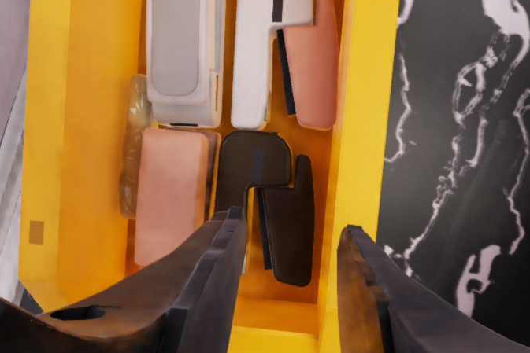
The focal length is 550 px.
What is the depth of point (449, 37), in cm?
24.6
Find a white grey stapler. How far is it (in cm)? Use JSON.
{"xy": [187, 90], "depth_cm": 21.4}
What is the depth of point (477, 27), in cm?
24.5
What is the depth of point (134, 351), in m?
0.062
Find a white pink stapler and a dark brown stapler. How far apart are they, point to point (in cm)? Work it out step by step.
White pink stapler: at (314, 88), depth ≈ 22.7 cm
Dark brown stapler: at (237, 155), depth ≈ 23.1 cm
Offset in the image plane ≈ 4.2 cm
Depth offset = 23.1 − 22.7 = 0.4 cm
Distance = √(offset in the image plane² + depth offset²) = √(4.2² + 0.4²) = 4.2 cm
